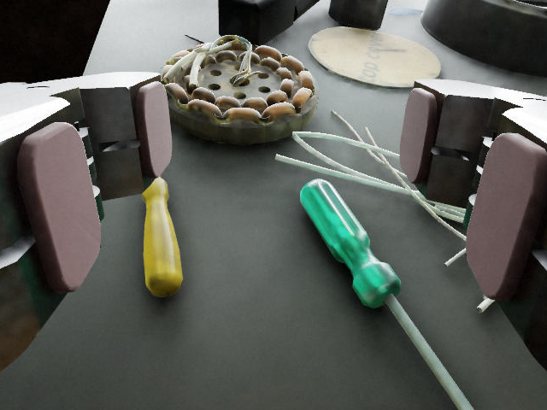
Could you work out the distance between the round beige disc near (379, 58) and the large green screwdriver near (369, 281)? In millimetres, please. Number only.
306
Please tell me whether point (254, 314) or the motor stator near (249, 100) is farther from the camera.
motor stator near (249, 100)
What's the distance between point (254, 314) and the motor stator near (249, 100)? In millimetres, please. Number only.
160
